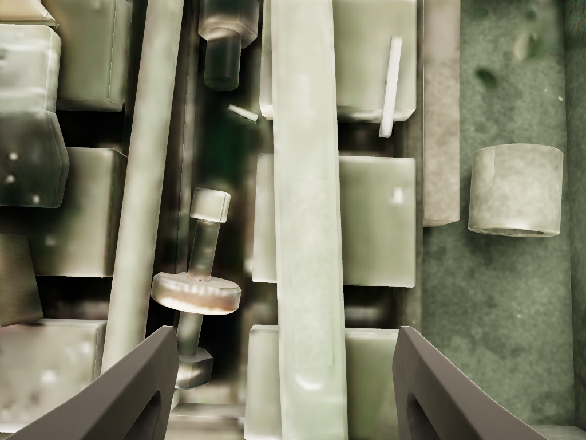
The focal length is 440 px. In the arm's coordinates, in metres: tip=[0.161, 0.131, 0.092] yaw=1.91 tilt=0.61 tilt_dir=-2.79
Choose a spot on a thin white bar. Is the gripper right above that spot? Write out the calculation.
Thin white bar: pixel (391, 57)
Spot straight below the gripper: (287, 327)
Gap right in the image ~ 0.032 m
Gap up in the image ~ 0.095 m
Image right, in the arm's axes = (cos(yaw), sin(yaw)) = (cos(1.91), sin(1.91)) = (-0.333, 0.943)
Image up, in the arm's axes = (-sin(yaw), cos(yaw)) = (-0.943, -0.333)
Move = gap right * image right + gap up * image up = 0.032 * (-0.333, 0.943) + 0.095 * (-0.943, -0.333) = (-0.100, -0.001) m
Goal = tip + move = (0.161, 0.131) + (-0.100, -0.001) = (0.061, 0.130) m
Length of the move = sqrt((-0.100)**2 + (-0.001)**2) = 0.100 m
Lined up (within 0.02 m)? 0.100 >= 0.02, so no
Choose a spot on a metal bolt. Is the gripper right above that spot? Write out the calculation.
Metal bolt: pixel (211, 295)
Spot straight below the gripper: (287, 327)
Gap right in the image ~ -0.027 m
Gap up in the image ~ 0.008 m
Image right, in the arm's axes = (cos(yaw), sin(yaw)) = (cos(1.91), sin(1.91)) = (-0.333, 0.943)
Image up, in the arm's axes = (-sin(yaw), cos(yaw)) = (-0.943, -0.333)
Move = gap right * image right + gap up * image up = -0.027 * (-0.333, 0.943) + 0.008 * (-0.943, -0.333) = (0.001, -0.028) m
Goal = tip + move = (0.161, 0.131) + (0.001, -0.028) = (0.162, 0.103) m
Length of the move = sqrt(0.001**2 + (-0.028)**2) = 0.028 m
Lined up (within 0.02 m)? 0.028 >= 0.02, so no
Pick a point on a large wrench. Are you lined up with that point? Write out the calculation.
Large wrench: pixel (300, 241)
Spot straight below the gripper: (287, 327)
Gap right in the image ~ 0.003 m
Gap up in the image ~ 0.029 m
Image right, in the arm's axes = (cos(yaw), sin(yaw)) = (cos(1.91), sin(1.91)) = (-0.333, 0.943)
Image up, in the arm's axes = (-sin(yaw), cos(yaw)) = (-0.943, -0.333)
Move = gap right * image right + gap up * image up = 0.003 * (-0.333, 0.943) + 0.029 * (-0.943, -0.333) = (-0.028, -0.007) m
Goal = tip + move = (0.161, 0.131) + (-0.028, -0.007) = (0.133, 0.124) m
Length of the move = sqrt((-0.028)**2 + (-0.007)**2) = 0.029 m
Lined up (within 0.02 m)? 0.029 >= 0.02, so no
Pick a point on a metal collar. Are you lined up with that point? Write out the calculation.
Metal collar: pixel (516, 194)
Spot straight below the gripper: (287, 327)
Gap right in the image ~ 0.085 m
Gap up in the image ~ 0.051 m
Image right, in the arm's axes = (cos(yaw), sin(yaw)) = (cos(1.91), sin(1.91)) = (-0.333, 0.943)
Image up, in the arm's axes = (-sin(yaw), cos(yaw)) = (-0.943, -0.333)
Move = gap right * image right + gap up * image up = 0.085 * (-0.333, 0.943) + 0.051 * (-0.943, -0.333) = (-0.076, 0.063) m
Goal = tip + move = (0.161, 0.131) + (-0.076, 0.063) = (0.085, 0.194) m
Length of the move = sqrt((-0.076)**2 + 0.063**2) = 0.099 m
Lined up (within 0.02 m)? 0.099 >= 0.02, so no
